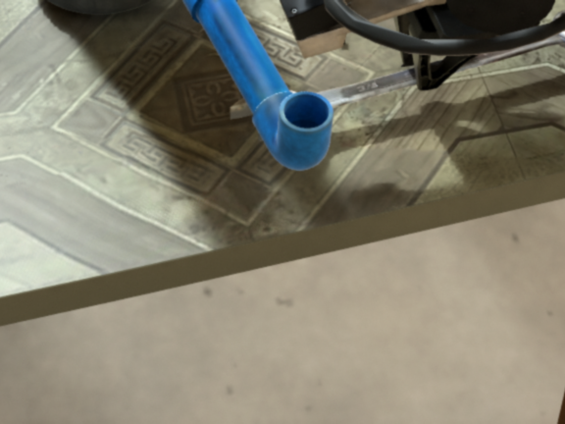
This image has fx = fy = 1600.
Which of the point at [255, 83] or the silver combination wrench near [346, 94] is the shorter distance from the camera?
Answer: point at [255, 83]
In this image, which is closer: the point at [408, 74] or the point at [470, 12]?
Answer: point at [470, 12]
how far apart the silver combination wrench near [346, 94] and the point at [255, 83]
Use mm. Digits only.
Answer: 249
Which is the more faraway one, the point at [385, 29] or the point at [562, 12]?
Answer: point at [562, 12]
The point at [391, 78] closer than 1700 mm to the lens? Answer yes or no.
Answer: yes
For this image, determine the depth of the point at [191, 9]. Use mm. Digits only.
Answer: 811
